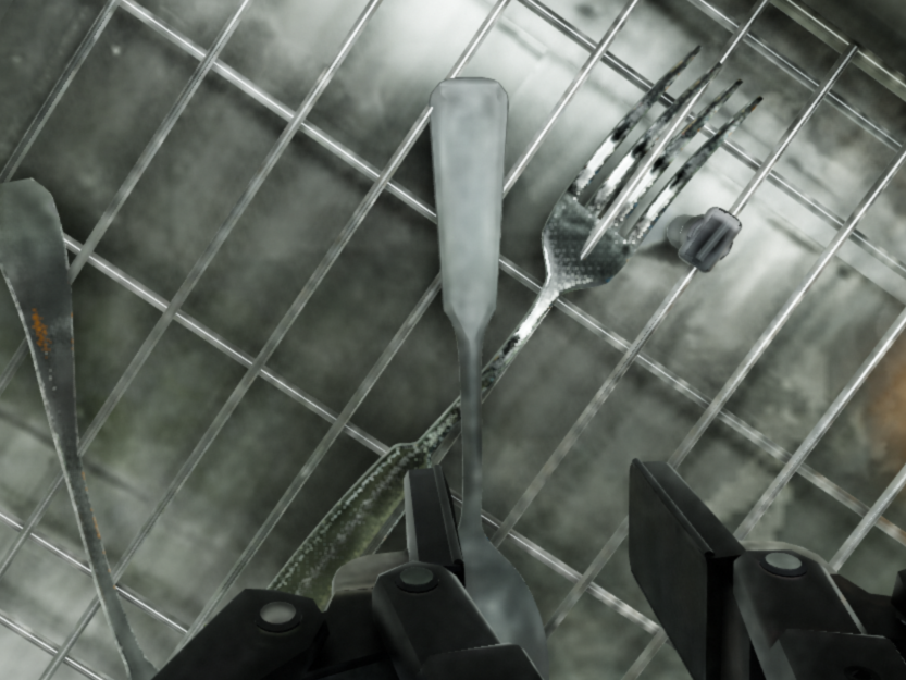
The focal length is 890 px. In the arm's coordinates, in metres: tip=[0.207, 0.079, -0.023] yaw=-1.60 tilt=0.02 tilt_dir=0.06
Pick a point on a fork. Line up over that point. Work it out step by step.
Fork: pixel (565, 214)
Spot straight below the gripper: (481, 399)
Offset right in the image ≈ 0.024 m
Offset up in the image ≈ 0.048 m
Image right, in the arm's axes = (cos(yaw), sin(yaw)) = (cos(-1.60), sin(-1.60)) = (-0.029, -1.000)
Image up, in the arm's axes = (-sin(yaw), cos(yaw)) = (1.000, -0.029)
Move = offset right · image right + offset up · image up = 0.024 · (-0.029, -1.000) + 0.048 · (1.000, -0.029) = (0.047, -0.025) m
New position = tip + move = (0.207, 0.079) + (0.047, -0.025) = (0.254, 0.054) m
Length of the move = √(0.047² + (-0.025)²) = 0.053 m
Lined up to begin with (within 0.02 m)? 0.053 ≥ 0.02, so no
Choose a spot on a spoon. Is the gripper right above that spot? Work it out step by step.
Spoon: pixel (474, 190)
Spot straight below the gripper: (481, 399)
Offset right in the image ≈ -0.001 m
Offset up in the image ≈ 0.055 m
Image right, in the arm's axes = (cos(yaw), sin(yaw)) = (cos(-1.60), sin(-1.60)) = (-0.029, -1.000)
Image up, in the arm's axes = (-sin(yaw), cos(yaw)) = (1.000, -0.029)
Move = offset right · image right + offset up · image up = -0.001 · (-0.029, -1.000) + 0.055 · (1.000, -0.029) = (0.055, -0.001) m
New position = tip + move = (0.207, 0.079) + (0.055, -0.001) = (0.262, 0.078) m
Length of the move = √(0.055² + (-0.001)²) = 0.055 m
Lined up (within 0.02 m)? 0.055 ≥ 0.02, so no
